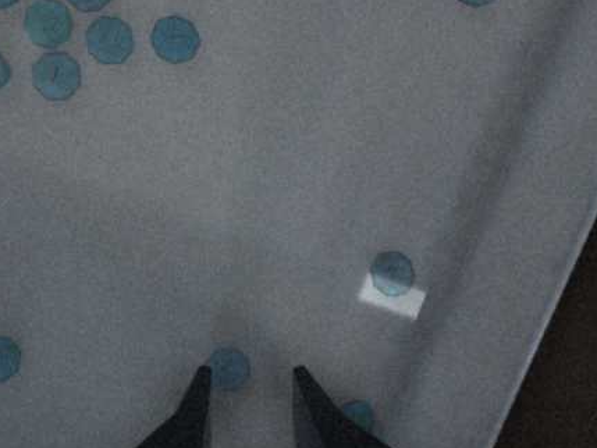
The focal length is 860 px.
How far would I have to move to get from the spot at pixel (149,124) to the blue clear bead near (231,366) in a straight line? 6.0 centimetres.
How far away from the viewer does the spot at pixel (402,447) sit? 21.2 centimetres.
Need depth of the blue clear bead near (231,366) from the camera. 20.3 centimetres.
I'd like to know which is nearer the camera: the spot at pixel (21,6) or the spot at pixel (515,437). The spot at pixel (21,6).
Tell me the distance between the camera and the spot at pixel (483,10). 20.1 centimetres.
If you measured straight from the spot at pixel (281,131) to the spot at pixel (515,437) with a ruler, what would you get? 9.9 centimetres.
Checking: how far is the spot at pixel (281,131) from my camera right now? 20.2 centimetres.
